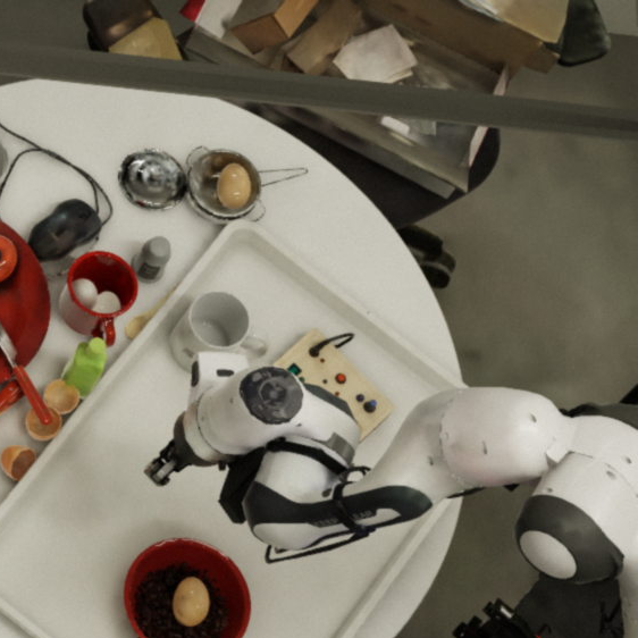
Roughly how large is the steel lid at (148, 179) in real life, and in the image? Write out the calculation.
Real size ≈ 9.2 cm
Edges: (118, 179), (185, 179)
Size in the image = 185 - 118 = 67 px
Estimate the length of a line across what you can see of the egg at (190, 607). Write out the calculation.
Real size ≈ 6.2 cm
Edges: (190, 576), (190, 626)
Size in the image = 626 - 576 = 50 px
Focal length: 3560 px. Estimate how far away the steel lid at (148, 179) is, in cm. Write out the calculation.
Distance from the camera = focal length × real size / size in the image = 3560 × 9.2 / 67 = 488.8 cm
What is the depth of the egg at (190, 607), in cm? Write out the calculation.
Distance from the camera = focal length × real size / size in the image = 3560 × 6.2 / 50 = 441.4 cm
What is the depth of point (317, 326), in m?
4.64
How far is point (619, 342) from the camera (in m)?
5.58
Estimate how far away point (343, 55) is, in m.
4.97
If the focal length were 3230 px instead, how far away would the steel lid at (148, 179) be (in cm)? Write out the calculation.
Distance from the camera = focal length × real size / size in the image = 3230 × 9.2 / 67 = 443.5 cm
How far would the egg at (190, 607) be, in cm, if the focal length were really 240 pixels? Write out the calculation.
Distance from the camera = focal length × real size / size in the image = 240 × 6.2 / 50 = 29.8 cm
